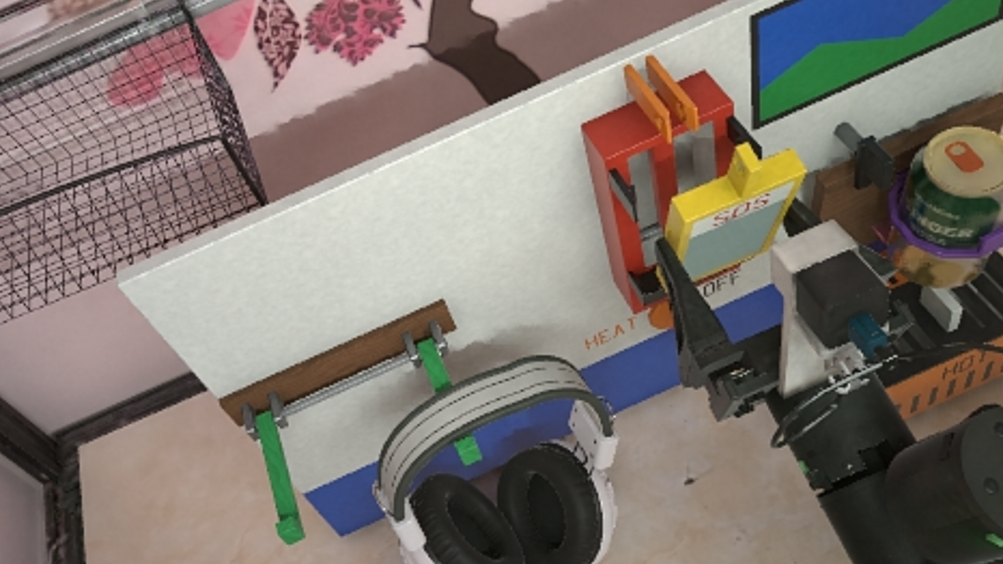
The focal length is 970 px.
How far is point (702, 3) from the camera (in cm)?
92.8
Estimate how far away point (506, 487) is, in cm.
76.1
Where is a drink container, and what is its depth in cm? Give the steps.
Location: (976, 184)
Edge pixels: (935, 245), (987, 129)
Span in pixels = sqrt((987 - 935)**2 + (245 - 129)**2) = 127 px
Real span ~ 8.2 cm
Distance from the camera = focal length * real span / span in pixels = 970 * 8.2 / 127 = 62.6 cm
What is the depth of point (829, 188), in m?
0.68
